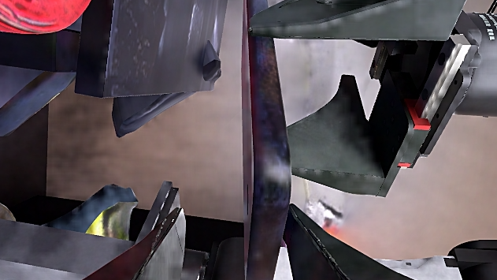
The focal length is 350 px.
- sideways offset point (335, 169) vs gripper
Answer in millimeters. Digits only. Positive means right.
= +57
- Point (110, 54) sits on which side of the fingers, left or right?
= left
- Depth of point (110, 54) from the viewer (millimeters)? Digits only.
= 354
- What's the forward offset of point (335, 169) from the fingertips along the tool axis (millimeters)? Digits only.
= 46
